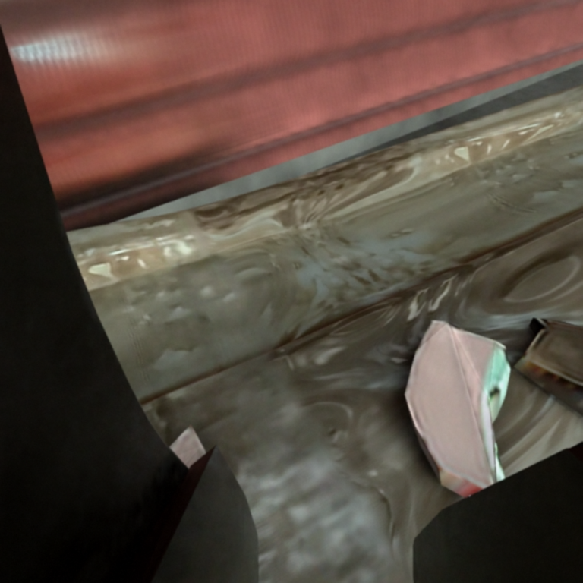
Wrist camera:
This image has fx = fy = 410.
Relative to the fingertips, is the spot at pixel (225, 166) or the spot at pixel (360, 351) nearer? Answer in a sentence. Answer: That would be the spot at pixel (360, 351).
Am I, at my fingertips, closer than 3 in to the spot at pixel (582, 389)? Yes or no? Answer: No
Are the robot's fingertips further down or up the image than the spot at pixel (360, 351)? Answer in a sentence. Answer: The robot's fingertips are further down in the image.
